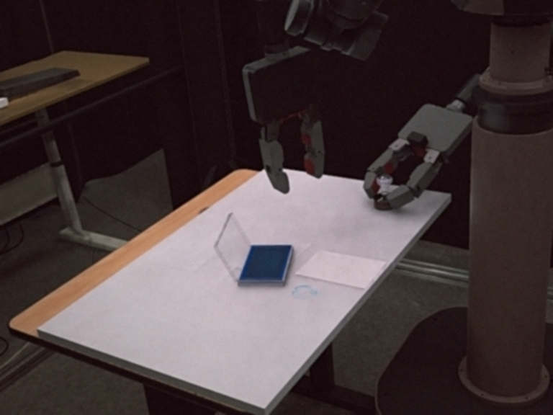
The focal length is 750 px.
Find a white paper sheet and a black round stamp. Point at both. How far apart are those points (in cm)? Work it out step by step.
White paper sheet: at (334, 267), depth ≈ 146.4 cm
Black round stamp: at (382, 197), depth ≈ 166.8 cm
Gap across the image ≈ 18.6 cm
Depth gap = 166.8 - 146.4 = 20.4 cm
Straight-line distance = sqrt(gap across the image^2 + depth gap^2) = sqrt(18.6^2 + 20.4^2) = 27.6 cm
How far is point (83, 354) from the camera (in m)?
1.315
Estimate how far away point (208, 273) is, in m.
1.490
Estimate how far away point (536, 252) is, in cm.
143.6
